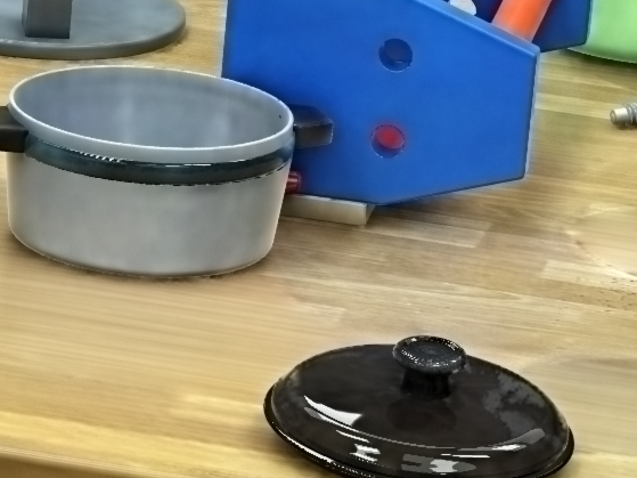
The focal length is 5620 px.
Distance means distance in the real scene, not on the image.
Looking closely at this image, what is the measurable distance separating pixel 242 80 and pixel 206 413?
27.5 centimetres

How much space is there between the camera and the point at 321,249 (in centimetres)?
246.6

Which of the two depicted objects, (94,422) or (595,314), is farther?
(595,314)

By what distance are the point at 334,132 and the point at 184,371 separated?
22.5 cm

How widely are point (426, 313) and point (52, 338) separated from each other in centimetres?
17.2

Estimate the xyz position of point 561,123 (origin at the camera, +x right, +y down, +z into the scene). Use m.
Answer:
(0.116, -0.055, 2.681)

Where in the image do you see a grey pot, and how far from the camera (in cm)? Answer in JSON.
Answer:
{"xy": [149, 209], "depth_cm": 238.9}

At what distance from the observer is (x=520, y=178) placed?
8.140 ft

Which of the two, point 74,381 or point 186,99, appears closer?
point 74,381

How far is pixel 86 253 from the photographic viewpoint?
94.59 inches

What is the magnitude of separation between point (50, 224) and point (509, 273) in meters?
0.205

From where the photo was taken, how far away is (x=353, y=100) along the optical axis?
2.483 metres

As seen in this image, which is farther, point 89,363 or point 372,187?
point 372,187

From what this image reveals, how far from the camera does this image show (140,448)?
86.86 inches

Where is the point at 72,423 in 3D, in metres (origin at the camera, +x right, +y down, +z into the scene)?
(-0.097, 0.073, 2.227)

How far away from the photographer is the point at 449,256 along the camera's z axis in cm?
247.3

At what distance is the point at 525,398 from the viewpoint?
2235 mm

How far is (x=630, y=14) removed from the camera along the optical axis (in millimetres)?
2768

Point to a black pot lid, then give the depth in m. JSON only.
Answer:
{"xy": [383, 412], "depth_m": 2.203}
